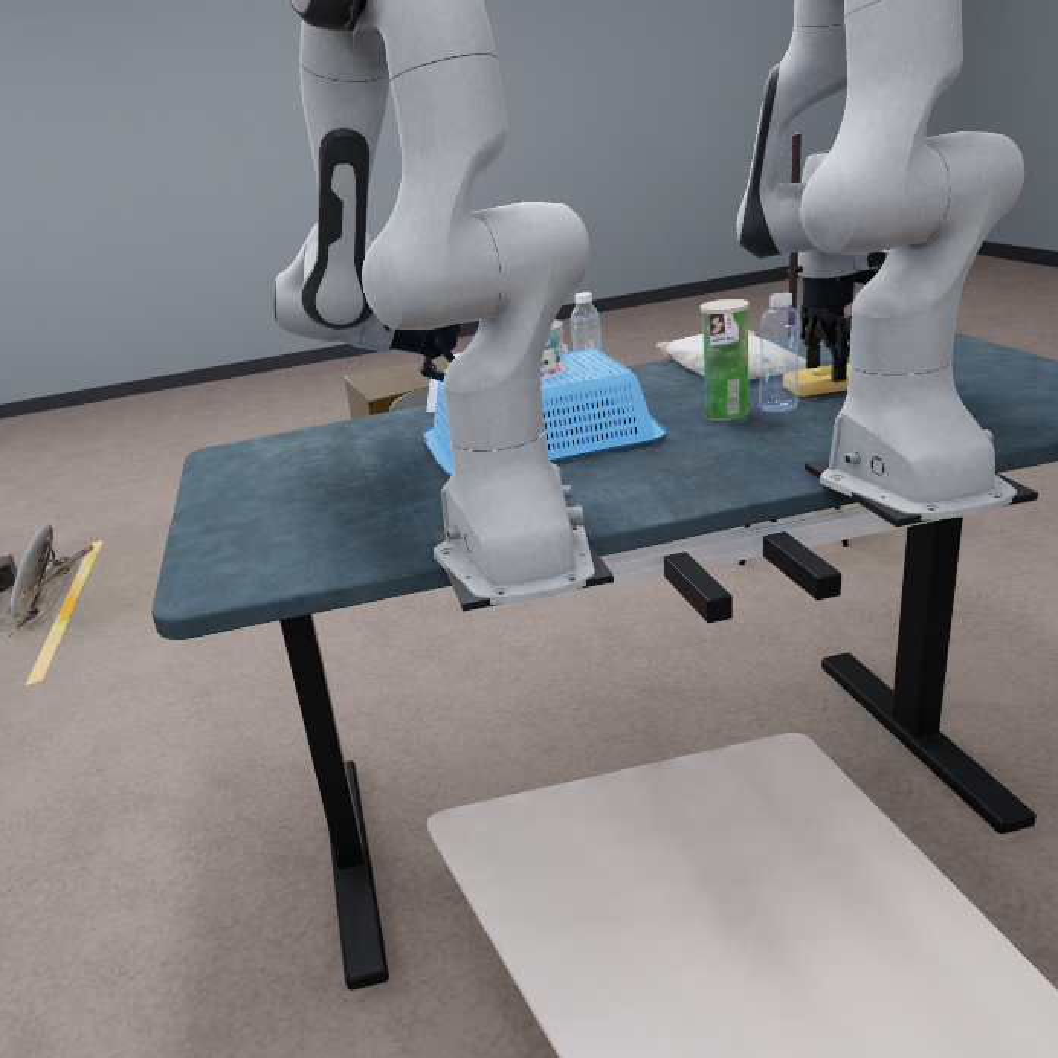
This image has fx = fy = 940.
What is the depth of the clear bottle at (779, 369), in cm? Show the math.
Physical size ≈ 15.7 cm
Edges: (778, 412), (781, 307)
Apparent size = sqrt((781 - 778)^2 + (412 - 307)^2) = 105 px
Depth = focal length * physical size / apparent size = 940 * 15.7 / 105 = 140.6 cm
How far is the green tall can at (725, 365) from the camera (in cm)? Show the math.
Physical size ≈ 16.7 cm
Edges: (725, 314), (727, 424)
Apparent size = sqrt((727 - 725)^2 + (424 - 314)^2) = 110 px
Depth = focal length * physical size / apparent size = 940 * 16.7 / 110 = 142.7 cm
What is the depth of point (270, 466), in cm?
156.7
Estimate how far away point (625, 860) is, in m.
1.417
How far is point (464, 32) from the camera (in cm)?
90.9
